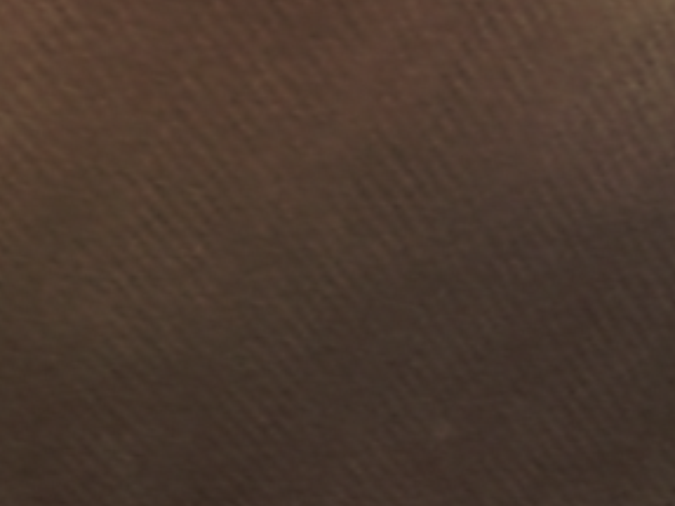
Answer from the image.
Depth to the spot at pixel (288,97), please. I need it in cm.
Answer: 12.0 cm
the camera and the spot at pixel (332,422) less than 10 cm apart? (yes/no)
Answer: No
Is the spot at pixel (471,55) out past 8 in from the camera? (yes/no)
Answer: No
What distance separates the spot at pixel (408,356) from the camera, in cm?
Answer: 13.2 cm
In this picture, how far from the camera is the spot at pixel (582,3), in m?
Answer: 0.118 m
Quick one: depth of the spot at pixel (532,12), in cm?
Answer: 11.8 cm
